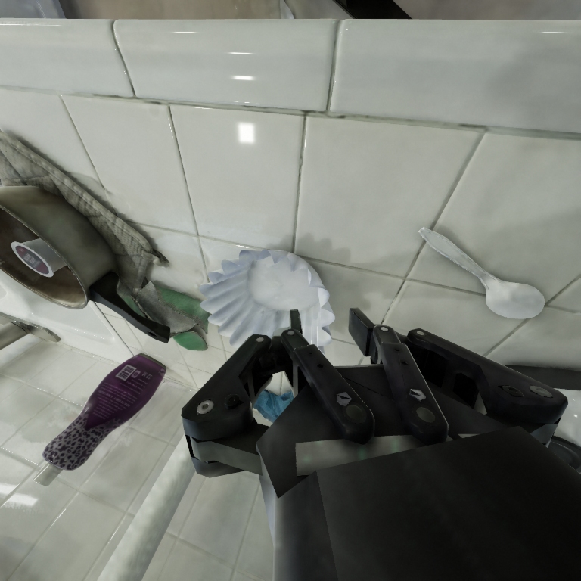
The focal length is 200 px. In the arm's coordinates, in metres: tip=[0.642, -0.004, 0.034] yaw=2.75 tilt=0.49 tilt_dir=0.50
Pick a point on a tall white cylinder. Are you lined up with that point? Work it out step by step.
Tall white cylinder: at (125, 560)
Where the gripper would land: (327, 298)
Error right in the image: about -0.207 m
Error up in the image: about -0.333 m
Image right, in the arm's axes = (cos(yaw), sin(yaw)) = (cos(2.75), sin(2.75)) = (-0.924, 0.382)
Image up, in the arm's axes = (-sin(yaw), cos(yaw)) = (-0.382, -0.924)
Move = error right * image right + error up * image up = -0.207 * (-0.924, 0.382) + (-0.333) * (-0.382, -0.924) = (0.318, 0.229) m
Target = tip + move = (0.642, -0.004) + (0.318, 0.229) = (0.960, 0.225) m
Distance to move = sqrt(0.318^2 + 0.229^2) = 0.392 m
Lined up (within 0.02 m)? 0.392 >= 0.02, so no
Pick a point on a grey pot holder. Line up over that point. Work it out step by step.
Grey pot holder: at (22, 163)
Where the gripper would land: (327, 298)
Error right in the image: about -0.345 m
Error up in the image: about 0.098 m
Image right, in the arm's axes = (cos(yaw), sin(yaw)) = (cos(2.75), sin(2.75)) = (-0.924, 0.382)
Image up, in the arm's axes = (-sin(yaw), cos(yaw)) = (-0.382, -0.924)
Move = error right * image right + error up * image up = -0.345 * (-0.924, 0.382) + 0.098 * (-0.382, -0.924) = (0.281, -0.222) m
Target = tip + move = (0.642, -0.004) + (0.281, -0.222) = (0.923, -0.226) m
Distance to move = sqrt(0.281^2 + (-0.222)^2) = 0.358 m
Lined up before moving (within 0.02 m)? 0.358 >= 0.02, so no
